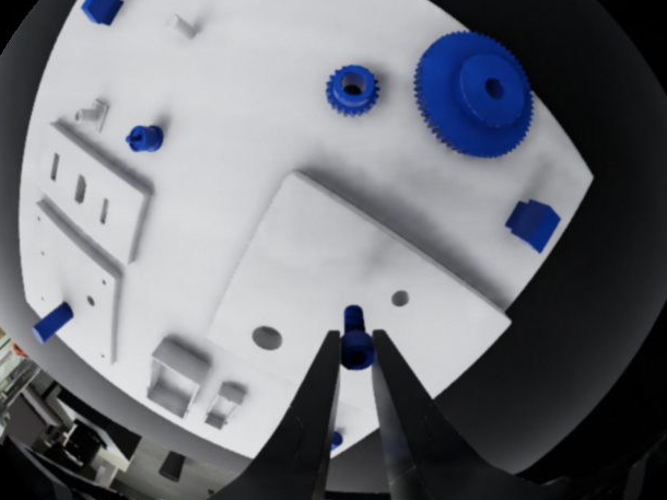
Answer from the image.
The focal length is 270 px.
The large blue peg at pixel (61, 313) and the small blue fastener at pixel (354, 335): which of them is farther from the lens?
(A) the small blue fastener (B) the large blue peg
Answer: (B)
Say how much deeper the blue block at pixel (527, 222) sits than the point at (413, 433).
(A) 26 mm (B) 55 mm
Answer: (B)
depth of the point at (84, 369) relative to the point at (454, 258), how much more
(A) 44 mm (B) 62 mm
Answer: (B)
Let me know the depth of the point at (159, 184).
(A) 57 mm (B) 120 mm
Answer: (B)
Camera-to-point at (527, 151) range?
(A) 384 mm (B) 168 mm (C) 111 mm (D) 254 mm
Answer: (C)
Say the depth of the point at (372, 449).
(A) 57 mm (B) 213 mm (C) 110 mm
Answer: (B)
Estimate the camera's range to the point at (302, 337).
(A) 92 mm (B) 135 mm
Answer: (B)
